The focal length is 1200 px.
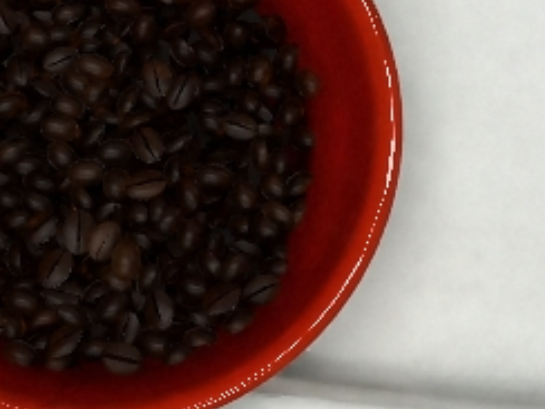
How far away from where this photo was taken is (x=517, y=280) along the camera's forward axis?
0.373 metres

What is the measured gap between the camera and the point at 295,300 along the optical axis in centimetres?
33.3

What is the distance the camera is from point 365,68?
32.9cm

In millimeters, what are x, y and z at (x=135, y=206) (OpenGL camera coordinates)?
(-39, 0, -351)

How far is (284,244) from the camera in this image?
0.357 meters

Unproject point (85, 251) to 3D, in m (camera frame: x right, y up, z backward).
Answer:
(-0.053, -0.013, -0.349)

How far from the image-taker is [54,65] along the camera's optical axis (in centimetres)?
35.3

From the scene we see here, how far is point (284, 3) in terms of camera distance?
1.171 feet

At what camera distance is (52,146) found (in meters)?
0.357

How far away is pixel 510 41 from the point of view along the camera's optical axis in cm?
37.9

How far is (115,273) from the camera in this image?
0.345 meters
